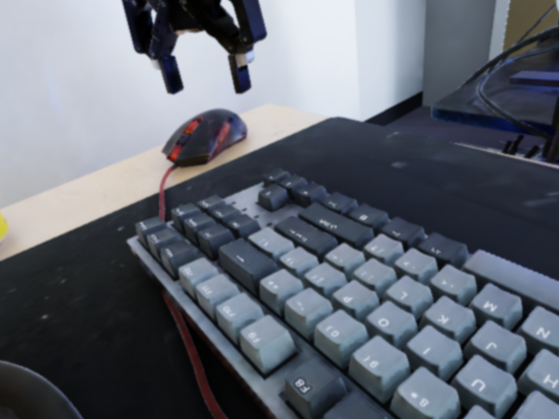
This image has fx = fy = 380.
Depth-wise, the surface at column 111, row 242 or the red cable @ column 185, row 335: which comes first?
[A] the surface at column 111, row 242 [B] the red cable @ column 185, row 335
Answer: B
please estimate depth for the surface at column 134, row 76
[A] 73.9 cm [B] 113.3 cm [C] 31.5 cm [D] 48.2 cm
Answer: A
What's the z-distance of the surface at column 115, row 329 from the camera?
[A] 21.8 cm [B] 34.8 cm
Answer: A
